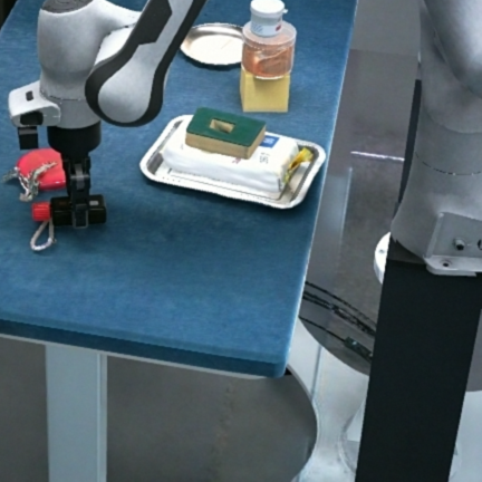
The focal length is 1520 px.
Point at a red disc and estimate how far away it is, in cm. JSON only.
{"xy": [42, 173], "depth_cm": 225.2}
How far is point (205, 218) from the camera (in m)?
2.19
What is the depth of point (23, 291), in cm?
205.0
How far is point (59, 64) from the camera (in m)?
1.98
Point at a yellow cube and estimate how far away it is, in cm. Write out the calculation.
Pixel: (266, 98)
Edges: (240, 89), (288, 92)
Span in pixels = √((288 − 240)² + (92 − 89)²) = 48 px
Real span ≈ 8.0 cm
Depth = focal length × real span ÷ span in pixels = 1520 × 8.0 ÷ 48 = 253.3 cm
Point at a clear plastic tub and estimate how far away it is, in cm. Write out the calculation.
Pixel: (276, 66)
Edges: (241, 57), (293, 63)
Span in pixels = √((293 − 241)² + (63 − 57)²) = 52 px
Real span ≈ 8.2 cm
Depth = focal length × real span ÷ span in pixels = 1520 × 8.2 ÷ 52 = 239.7 cm
